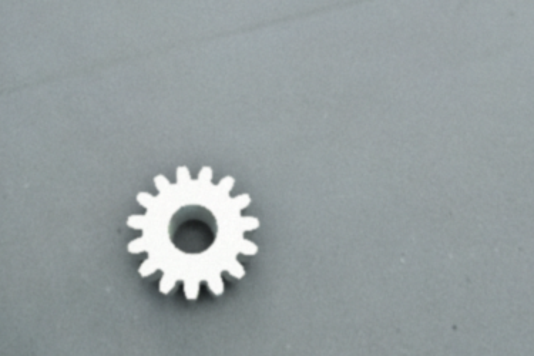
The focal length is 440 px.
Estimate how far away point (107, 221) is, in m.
0.164
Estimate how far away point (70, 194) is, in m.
0.168
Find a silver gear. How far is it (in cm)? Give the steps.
Location: (164, 252)
Edge pixels: (144, 278), (230, 198)
Size in pixels = √((230 - 144)² + (278 - 198)²) = 117 px
True size ≈ 3.6 cm
Depth = focal length · true size / size in pixels = 440 · 3.6 / 117 = 13.5 cm
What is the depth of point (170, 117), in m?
0.181
